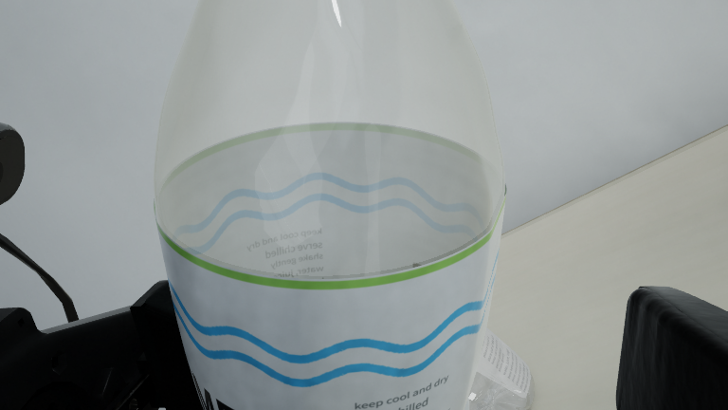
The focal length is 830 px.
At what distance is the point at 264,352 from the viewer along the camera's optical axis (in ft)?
0.475

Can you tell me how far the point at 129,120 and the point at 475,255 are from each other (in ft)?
2.006

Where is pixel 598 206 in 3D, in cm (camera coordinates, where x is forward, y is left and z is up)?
(56.1, -15.9, -0.1)

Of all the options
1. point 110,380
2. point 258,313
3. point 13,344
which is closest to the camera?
point 258,313

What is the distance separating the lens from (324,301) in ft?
0.450

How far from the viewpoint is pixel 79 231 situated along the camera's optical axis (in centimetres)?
86.2

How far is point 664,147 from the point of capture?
539 millimetres

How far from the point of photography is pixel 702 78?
1.629 ft

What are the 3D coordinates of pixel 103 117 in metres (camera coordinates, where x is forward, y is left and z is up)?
(0.721, 0.226, 0.076)

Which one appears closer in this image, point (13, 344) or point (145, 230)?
point (13, 344)

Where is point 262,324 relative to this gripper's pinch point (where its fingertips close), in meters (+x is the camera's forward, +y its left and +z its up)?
(0.016, 0.007, 0.001)

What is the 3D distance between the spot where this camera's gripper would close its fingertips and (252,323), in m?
0.019

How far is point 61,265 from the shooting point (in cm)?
92.4

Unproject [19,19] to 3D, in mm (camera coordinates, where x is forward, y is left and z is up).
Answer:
(674, 280, 150)

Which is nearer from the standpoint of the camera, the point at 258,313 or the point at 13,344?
the point at 258,313

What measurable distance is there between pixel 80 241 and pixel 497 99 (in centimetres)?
51.3

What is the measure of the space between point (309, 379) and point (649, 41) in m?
0.410

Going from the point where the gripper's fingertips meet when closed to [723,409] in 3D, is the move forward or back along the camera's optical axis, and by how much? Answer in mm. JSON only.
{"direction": "back", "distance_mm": 33}

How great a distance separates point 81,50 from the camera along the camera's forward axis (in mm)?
673

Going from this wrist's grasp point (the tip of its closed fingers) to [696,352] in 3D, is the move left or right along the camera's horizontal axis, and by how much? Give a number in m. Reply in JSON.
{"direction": "right", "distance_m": 0.050}

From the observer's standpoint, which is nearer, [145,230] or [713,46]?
[713,46]

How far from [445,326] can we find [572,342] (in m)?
0.351

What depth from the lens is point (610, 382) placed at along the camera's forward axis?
42.9 cm

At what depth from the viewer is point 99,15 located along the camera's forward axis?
0.639m

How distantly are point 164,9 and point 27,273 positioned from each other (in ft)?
1.592

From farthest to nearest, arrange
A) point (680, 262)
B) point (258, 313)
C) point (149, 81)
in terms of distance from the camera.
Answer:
point (149, 81) → point (680, 262) → point (258, 313)
